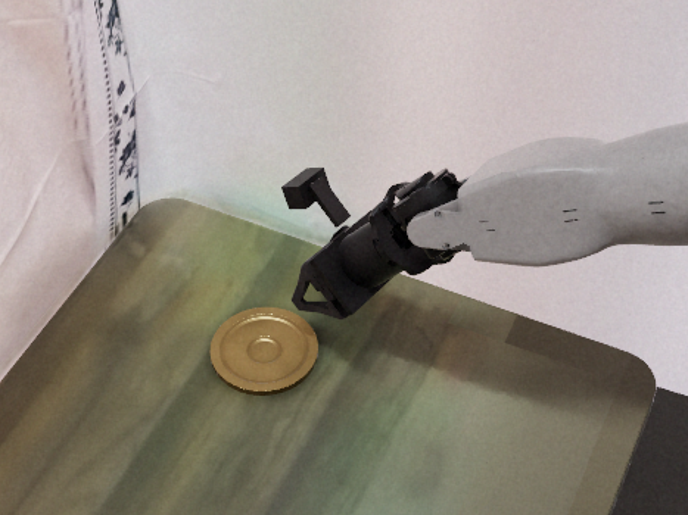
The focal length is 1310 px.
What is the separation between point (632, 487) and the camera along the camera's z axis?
83.26 inches

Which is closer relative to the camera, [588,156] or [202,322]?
[588,156]

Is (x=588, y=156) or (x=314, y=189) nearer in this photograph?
(x=588, y=156)

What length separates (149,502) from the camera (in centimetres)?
124.8

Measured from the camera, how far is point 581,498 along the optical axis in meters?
1.25

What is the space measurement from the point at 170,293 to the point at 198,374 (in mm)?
116

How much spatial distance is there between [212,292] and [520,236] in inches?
16.86

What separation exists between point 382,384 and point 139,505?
271 mm

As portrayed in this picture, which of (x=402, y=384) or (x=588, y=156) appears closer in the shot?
(x=588, y=156)

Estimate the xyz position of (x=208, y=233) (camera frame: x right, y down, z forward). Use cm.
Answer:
(-15.2, -2.7, 148.5)

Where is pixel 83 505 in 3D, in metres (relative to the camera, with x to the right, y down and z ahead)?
(-0.245, 0.234, 1.247)

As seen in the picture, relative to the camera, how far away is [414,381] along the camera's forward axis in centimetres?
134.2

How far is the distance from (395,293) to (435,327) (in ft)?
0.21

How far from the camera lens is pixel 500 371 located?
1350 millimetres

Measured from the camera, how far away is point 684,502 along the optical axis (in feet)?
6.87

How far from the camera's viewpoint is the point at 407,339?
1.38 meters

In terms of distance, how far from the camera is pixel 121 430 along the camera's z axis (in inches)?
51.35

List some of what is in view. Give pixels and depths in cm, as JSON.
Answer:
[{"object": "round gold lid", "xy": [248, 367], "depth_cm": 134.9}]
